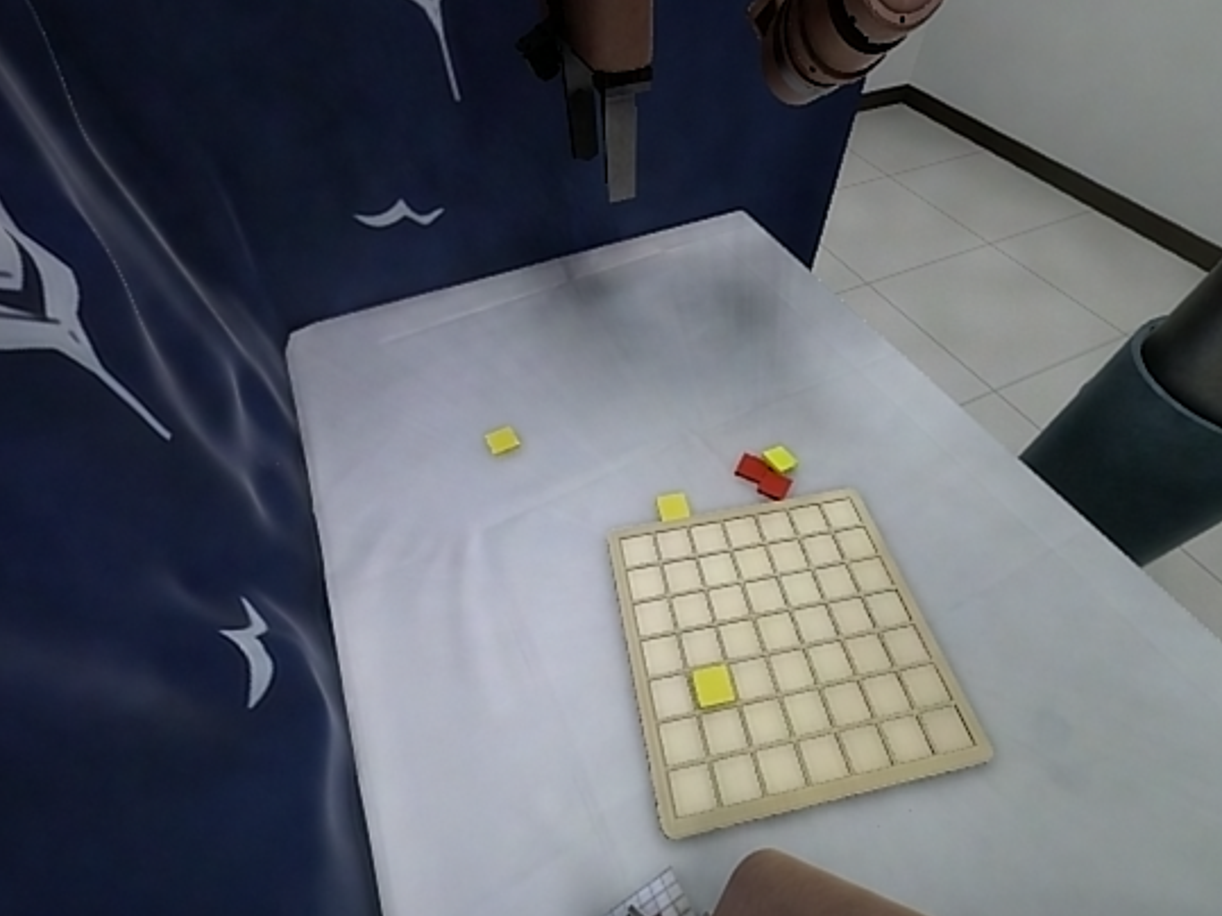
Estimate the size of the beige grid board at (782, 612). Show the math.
True span ≈ 22.2 cm
Edge pixels: (756, 506), (829, 799)
Span in pixels = √((829 − 756)² + (799 − 506)²) = 302 px
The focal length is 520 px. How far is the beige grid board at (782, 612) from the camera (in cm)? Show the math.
Depth = focal length × true span / span in pixels = 520 × 22.2 / 302 = 38.2 cm
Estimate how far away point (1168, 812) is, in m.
0.33
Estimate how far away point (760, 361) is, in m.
0.56
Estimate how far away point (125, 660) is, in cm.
22.4
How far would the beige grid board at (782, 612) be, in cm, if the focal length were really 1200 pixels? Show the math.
Depth = focal length × true span / span in pixels = 1200 × 22.2 / 302 = 88.2 cm
